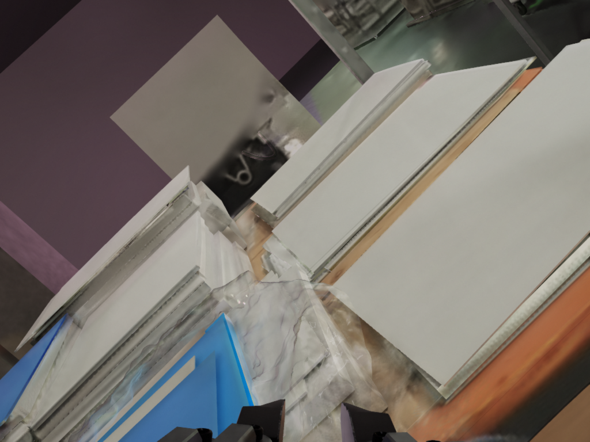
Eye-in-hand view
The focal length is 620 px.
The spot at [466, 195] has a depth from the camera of 55.0 cm.
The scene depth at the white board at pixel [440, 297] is 45.3 cm.
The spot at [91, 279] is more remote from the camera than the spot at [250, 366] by 51.0 cm.
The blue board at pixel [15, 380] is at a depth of 84.1 cm.
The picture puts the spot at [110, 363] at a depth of 67.3 cm.
